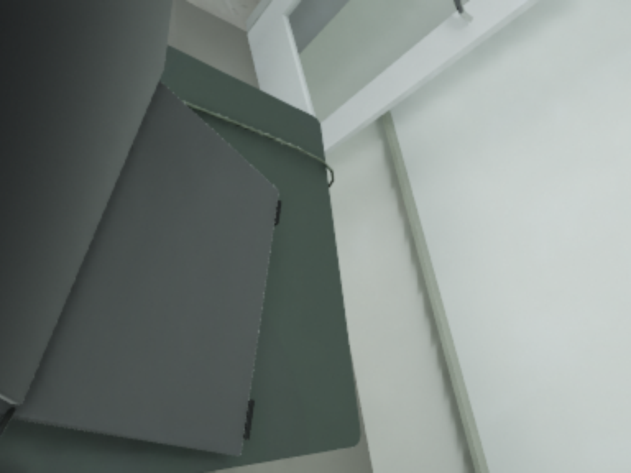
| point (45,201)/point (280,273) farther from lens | point (280,273) |
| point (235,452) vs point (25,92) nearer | point (25,92) |
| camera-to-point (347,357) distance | 625 mm |
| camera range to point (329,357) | 599 mm |
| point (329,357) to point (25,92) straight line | 538 mm |
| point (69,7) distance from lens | 149 mm |
